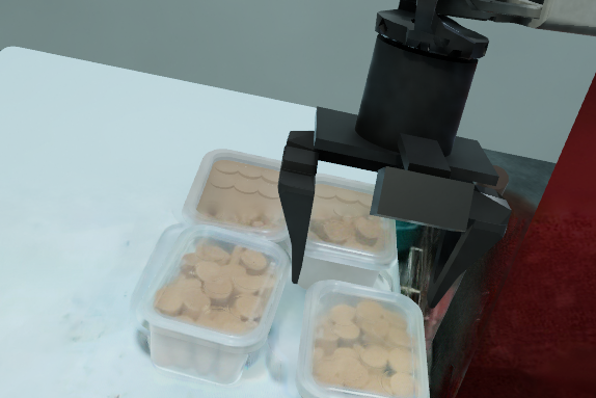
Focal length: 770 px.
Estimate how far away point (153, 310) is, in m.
0.457
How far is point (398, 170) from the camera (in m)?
0.349
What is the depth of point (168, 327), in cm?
45.1
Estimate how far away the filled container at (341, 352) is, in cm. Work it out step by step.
Physical span ≈ 7.9 cm
Edge pixels: (298, 359), (427, 375)
Span in pixels = √((427 - 298)² + (375 - 359)²) = 130 px
Depth = focal length × physical span / span in pixels = 770 × 7.9 / 130 = 46.8 cm
